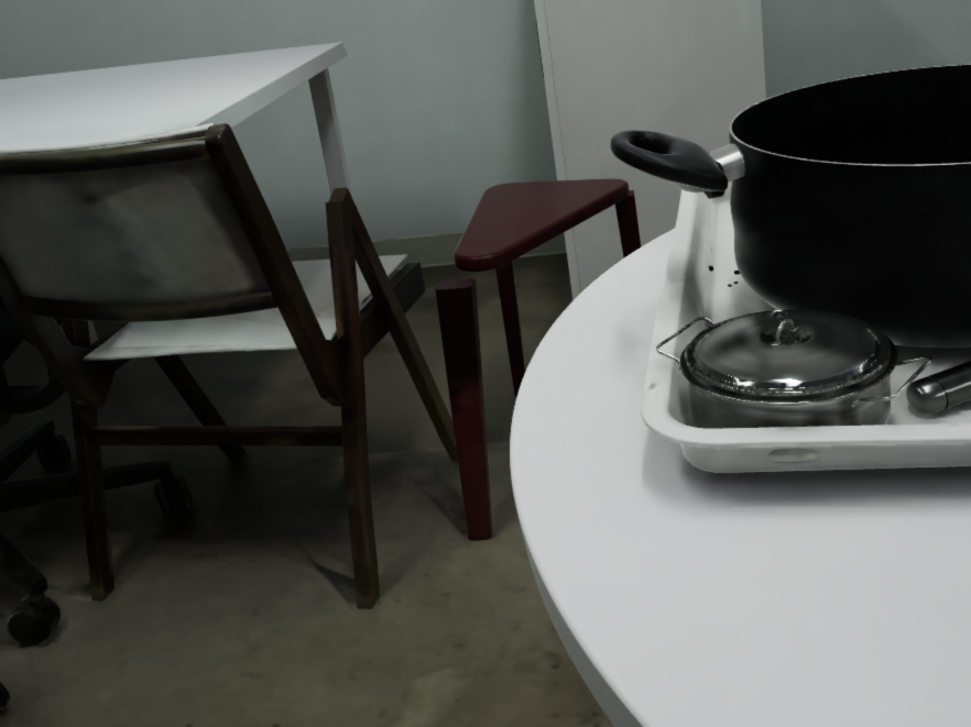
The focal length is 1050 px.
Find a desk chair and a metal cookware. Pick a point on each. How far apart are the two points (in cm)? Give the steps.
Desk chair: at (52, 488), depth ≈ 180.7 cm
Metal cookware: at (802, 360), depth ≈ 45.6 cm
Offset in the image plane ≈ 102.3 cm
Depth offset = 180.7 − 45.6 = 135.1 cm
Distance = √(offset in the image plane² + depth offset²) = √(102.3² + 135.1²) = 169.5 cm
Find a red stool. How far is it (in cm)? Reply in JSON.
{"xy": [501, 238], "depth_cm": 168.8}
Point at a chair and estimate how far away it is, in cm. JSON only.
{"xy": [93, 255], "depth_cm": 136.7}
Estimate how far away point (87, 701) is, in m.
1.443
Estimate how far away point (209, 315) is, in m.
1.382
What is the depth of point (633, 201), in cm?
191.7
